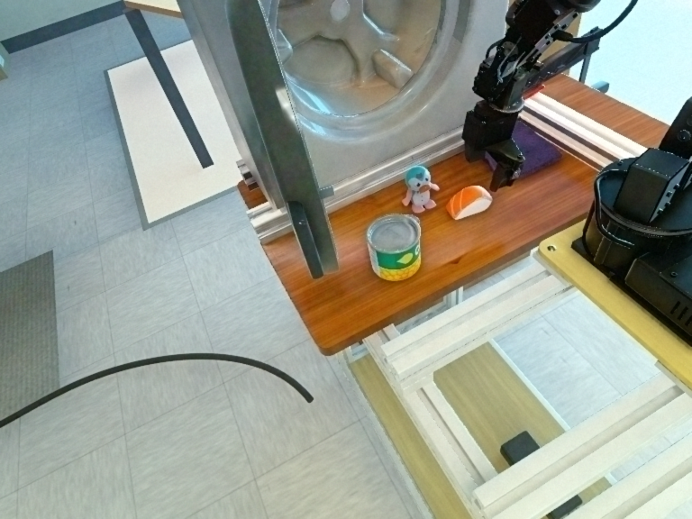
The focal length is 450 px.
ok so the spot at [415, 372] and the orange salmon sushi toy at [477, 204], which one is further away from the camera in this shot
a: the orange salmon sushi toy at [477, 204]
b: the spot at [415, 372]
a

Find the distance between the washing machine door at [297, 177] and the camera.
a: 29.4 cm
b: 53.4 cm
a

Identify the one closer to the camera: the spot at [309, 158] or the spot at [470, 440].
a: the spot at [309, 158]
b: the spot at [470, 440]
a

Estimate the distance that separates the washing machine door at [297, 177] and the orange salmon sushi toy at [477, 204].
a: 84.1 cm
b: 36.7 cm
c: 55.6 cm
b

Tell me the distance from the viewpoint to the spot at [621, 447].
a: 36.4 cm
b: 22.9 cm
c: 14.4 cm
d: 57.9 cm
a

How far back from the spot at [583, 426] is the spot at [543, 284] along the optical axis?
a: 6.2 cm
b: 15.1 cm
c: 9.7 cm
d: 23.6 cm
c

